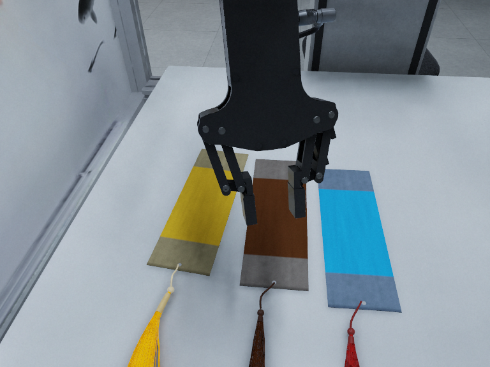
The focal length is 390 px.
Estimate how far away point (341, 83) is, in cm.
70.9
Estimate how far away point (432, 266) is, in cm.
41.2
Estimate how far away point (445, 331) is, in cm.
36.0
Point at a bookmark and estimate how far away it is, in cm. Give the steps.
Location: (369, 271)
Endpoints: (325, 271), (389, 257)
Size in the image = sqrt((389 - 325)^2 + (271 - 257)^2) = 66 px
True size: about 7.4 cm
Depth = focal length * true size / size in the image = 390 * 7.4 / 66 = 43.7 cm
